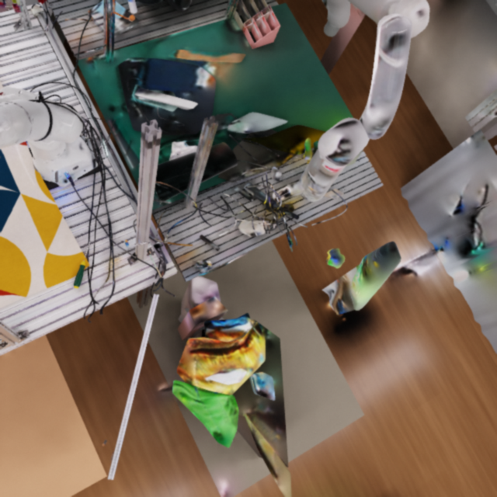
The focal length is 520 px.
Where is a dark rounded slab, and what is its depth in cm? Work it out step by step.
Pixel: (195, 78)
Endpoints: (123, 92), (214, 102)
Size in pixels = √((214 - 123)² + (102 - 92)²) = 92 px
Physical size ≈ 35.8 cm
Depth = focal length × physical size / size in pixels = 520 × 35.8 / 92 = 202.3 cm
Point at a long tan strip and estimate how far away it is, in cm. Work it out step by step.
Pixel: (184, 53)
Endpoints: (170, 54), (243, 58)
Size in pixels = √((243 - 170)² + (58 - 54)²) = 73 px
Physical size ≈ 31.0 cm
Depth = focal length × physical size / size in pixels = 520 × 31.0 / 73 = 220.8 cm
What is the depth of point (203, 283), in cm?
210.4
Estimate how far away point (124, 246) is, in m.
1.835
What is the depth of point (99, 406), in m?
2.351
